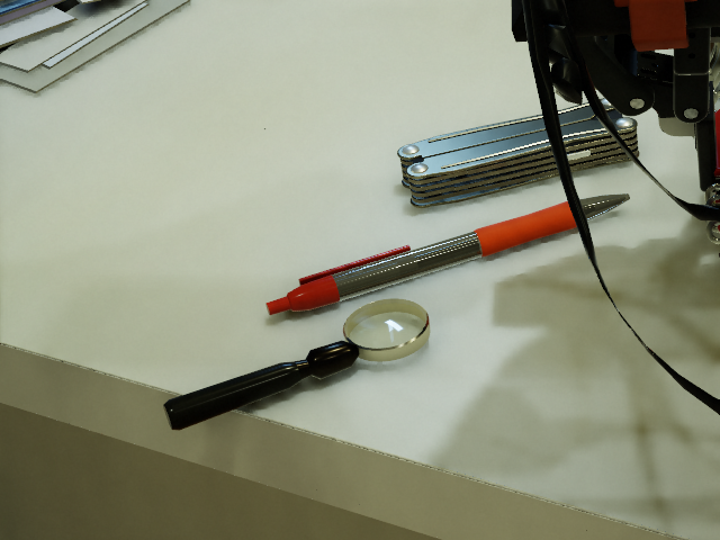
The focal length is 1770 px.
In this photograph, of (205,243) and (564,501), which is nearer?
(564,501)

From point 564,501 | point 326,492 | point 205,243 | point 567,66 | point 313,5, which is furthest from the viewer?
point 313,5

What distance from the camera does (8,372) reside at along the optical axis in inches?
26.63

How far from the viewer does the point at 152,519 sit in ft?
2.59

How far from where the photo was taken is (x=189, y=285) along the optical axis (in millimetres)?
681

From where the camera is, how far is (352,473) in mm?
597

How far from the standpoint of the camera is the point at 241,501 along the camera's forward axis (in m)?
0.74

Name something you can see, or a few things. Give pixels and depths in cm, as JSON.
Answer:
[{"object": "red gray pen", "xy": [558, 221], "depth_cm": 66.7}, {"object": "silver multitool", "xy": [475, 164], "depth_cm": 69.3}, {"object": "magnifier", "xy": [386, 323], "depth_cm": 62.7}]

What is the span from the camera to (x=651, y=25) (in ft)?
1.52

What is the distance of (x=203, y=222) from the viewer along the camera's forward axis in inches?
28.25

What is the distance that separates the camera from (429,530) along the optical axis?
59.2 cm

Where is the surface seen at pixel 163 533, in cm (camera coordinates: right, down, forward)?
(-8.8, 11.8, 79.0)

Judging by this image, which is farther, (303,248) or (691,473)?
(303,248)

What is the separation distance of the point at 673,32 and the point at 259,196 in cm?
29.2

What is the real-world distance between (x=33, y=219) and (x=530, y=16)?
339mm

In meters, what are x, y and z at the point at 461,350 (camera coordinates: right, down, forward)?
(0.036, 0.028, 0.621)

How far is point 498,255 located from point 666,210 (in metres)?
0.07

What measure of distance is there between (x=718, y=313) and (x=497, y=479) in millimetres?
111
